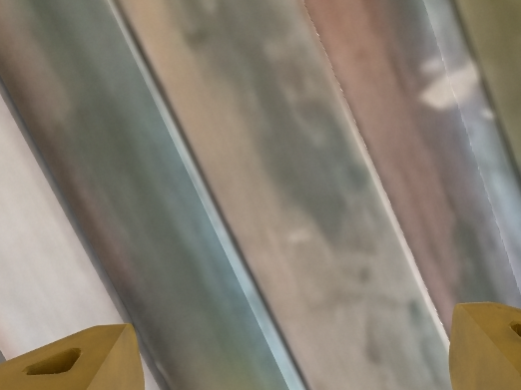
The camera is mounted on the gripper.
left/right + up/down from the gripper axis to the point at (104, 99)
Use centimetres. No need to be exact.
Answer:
left: 5 / down: 2
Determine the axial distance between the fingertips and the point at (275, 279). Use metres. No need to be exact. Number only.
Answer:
0.10
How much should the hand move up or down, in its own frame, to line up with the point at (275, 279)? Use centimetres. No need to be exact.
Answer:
down: 8
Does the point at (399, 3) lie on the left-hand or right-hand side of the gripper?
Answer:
right
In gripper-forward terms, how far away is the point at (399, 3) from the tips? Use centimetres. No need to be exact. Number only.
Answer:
12
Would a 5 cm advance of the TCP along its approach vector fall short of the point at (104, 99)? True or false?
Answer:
true
